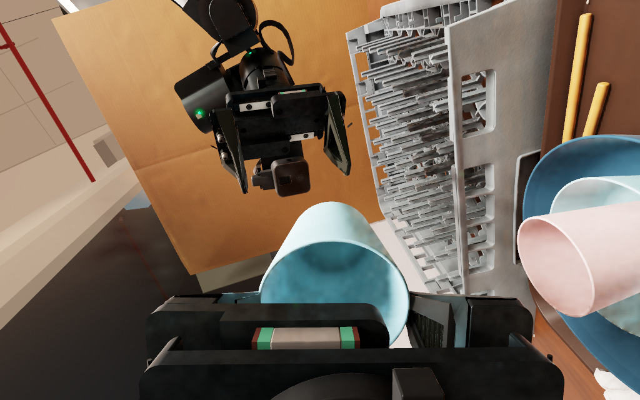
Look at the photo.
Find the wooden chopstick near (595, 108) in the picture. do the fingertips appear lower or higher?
lower
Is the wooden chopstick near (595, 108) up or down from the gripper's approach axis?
up
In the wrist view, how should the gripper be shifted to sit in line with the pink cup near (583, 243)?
right by 0.17 m, up by 0.02 m
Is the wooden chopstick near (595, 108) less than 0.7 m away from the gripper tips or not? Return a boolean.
true
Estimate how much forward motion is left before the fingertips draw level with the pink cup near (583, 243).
around 0.04 m
